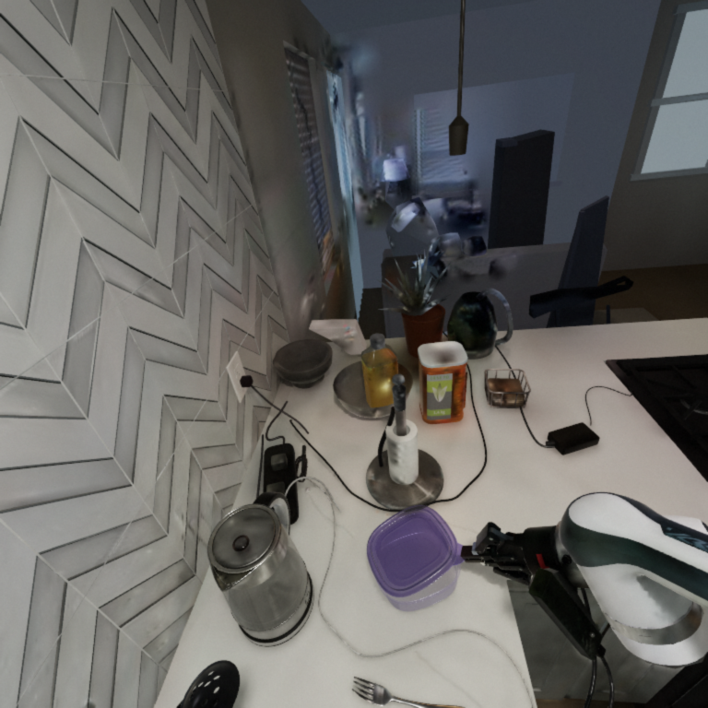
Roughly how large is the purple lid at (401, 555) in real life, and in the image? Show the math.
True size ≈ 17.1 cm
Opposite edges: (374, 575), (447, 524)
Size in the image = √((447 − 374)² + (575 − 524)²) = 89 px
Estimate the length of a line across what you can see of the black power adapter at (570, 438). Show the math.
True size ≈ 11.0 cm
Opposite edges: (554, 444), (593, 432)
Size in the image = √((593 − 554)² + (444 − 432)²) = 41 px
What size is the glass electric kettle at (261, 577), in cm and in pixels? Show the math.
True size ≈ 24.7 cm
Opposite edges: (241, 506), (278, 636)
Size in the image = √((278 − 241)² + (636 − 506)²) = 135 px
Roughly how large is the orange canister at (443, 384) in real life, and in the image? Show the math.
True size ≈ 24.3 cm
Opposite edges: (442, 342), (444, 423)
Size in the image = √((444 − 442)² + (423 − 342)²) = 81 px
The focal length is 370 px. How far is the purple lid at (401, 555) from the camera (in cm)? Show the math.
Distance = focal length × true size / size in the image = 370 × 17.1 / 89 = 71.1 cm
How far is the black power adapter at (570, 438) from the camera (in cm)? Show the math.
Distance = focal length × true size / size in the image = 370 × 11.0 / 41 = 99.3 cm
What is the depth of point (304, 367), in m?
1.357
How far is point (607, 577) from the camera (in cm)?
39.4
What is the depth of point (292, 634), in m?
0.691
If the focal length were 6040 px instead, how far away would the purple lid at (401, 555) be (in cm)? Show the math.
Distance = focal length × true size / size in the image = 6040 × 17.1 / 89 = 1160.5 cm
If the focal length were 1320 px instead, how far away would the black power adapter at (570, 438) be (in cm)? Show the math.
Distance = focal length × true size / size in the image = 1320 × 11.0 / 41 = 354.1 cm
